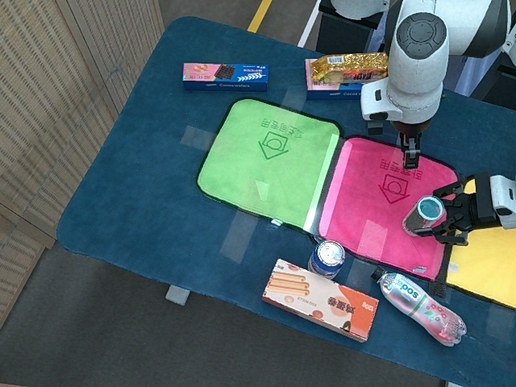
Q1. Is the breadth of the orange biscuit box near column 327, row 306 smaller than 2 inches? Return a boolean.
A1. False

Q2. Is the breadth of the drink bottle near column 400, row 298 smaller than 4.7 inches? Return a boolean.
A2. True

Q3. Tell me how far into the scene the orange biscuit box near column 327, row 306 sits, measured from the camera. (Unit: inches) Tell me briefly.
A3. Approximately 37.9 inches.

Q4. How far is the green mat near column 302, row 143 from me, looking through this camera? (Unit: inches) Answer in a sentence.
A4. I'd estimate 45.9 inches.

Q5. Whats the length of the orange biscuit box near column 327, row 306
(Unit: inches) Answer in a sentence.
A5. That's around 8.7 inches.

